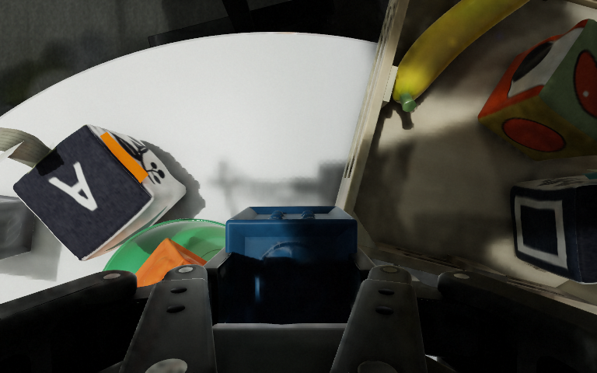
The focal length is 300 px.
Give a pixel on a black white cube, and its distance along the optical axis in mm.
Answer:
[69,186], 226 mm

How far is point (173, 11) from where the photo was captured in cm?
103.5

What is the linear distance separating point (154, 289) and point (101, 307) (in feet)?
0.10

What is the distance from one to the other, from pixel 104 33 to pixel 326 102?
110.7 centimetres

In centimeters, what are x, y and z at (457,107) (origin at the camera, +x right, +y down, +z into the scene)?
(16.1, -8.0, 30.2)

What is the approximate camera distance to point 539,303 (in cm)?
6.5

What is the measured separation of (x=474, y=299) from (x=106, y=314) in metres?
0.10

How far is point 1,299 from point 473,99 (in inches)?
20.76

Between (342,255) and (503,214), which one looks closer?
(342,255)

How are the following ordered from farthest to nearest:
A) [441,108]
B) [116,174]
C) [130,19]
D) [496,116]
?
[130,19] → [441,108] → [496,116] → [116,174]

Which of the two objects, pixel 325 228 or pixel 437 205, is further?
pixel 437 205

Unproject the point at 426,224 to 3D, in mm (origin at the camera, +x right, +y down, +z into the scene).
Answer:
(131, 39, 305)

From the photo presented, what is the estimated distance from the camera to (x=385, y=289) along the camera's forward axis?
6.3 centimetres

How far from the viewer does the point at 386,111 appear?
30.1 centimetres

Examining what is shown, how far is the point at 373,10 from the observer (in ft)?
3.41

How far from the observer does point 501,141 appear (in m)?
0.30

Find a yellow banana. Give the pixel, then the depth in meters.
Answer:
(418,58), 0.263 meters

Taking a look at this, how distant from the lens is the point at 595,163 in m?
0.30

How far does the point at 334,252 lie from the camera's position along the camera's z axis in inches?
4.89
